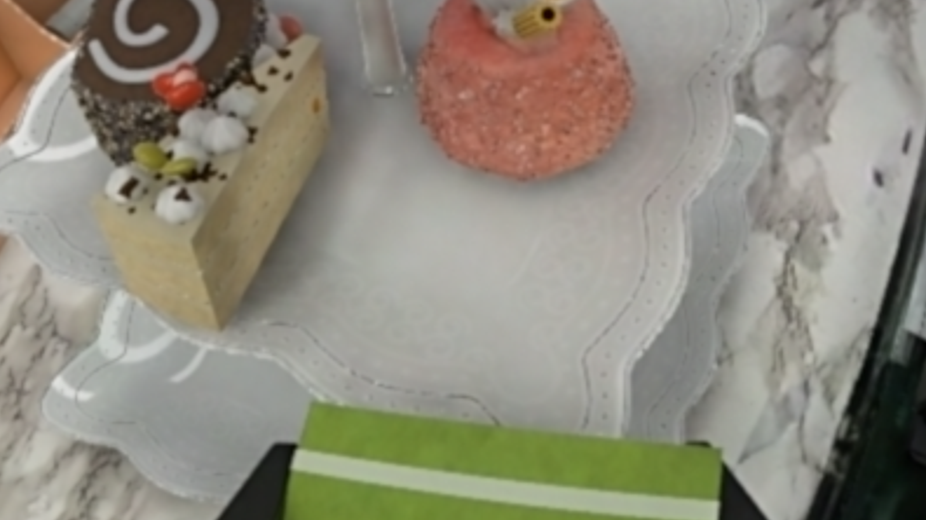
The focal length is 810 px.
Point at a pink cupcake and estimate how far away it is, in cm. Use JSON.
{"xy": [507, 76], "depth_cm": 18.5}
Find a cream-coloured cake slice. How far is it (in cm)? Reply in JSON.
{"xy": [195, 268], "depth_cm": 15.6}
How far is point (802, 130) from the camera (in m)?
0.384
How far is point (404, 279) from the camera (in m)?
0.194
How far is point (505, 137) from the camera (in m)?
0.195
